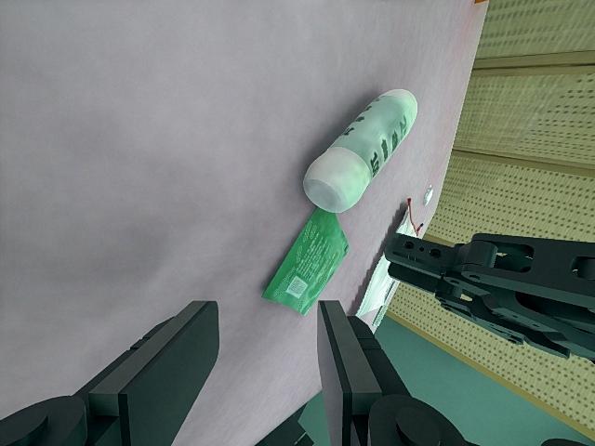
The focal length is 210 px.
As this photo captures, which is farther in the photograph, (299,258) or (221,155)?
(299,258)

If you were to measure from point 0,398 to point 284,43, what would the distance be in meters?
0.158

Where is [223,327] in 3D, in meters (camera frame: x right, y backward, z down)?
(-0.046, -0.129, 0.065)

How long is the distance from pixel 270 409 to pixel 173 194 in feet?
0.941

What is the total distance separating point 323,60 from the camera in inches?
4.37

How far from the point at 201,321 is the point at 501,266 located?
0.521 feet

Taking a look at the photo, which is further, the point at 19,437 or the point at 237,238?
the point at 237,238

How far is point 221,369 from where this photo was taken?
0.144 meters

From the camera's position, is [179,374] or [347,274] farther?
[347,274]

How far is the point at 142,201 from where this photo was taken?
7.2cm

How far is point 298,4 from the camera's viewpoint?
8.9 cm

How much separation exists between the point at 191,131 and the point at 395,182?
0.282 metres

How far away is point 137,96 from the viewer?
62mm

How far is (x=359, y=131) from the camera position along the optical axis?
0.128m

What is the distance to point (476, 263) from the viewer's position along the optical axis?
0.108 metres

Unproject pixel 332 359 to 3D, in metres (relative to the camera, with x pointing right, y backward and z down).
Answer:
(0.007, -0.044, 0.029)

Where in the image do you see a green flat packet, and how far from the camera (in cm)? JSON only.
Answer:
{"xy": [324, 245], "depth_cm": 18.5}

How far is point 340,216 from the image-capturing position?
7.80 inches
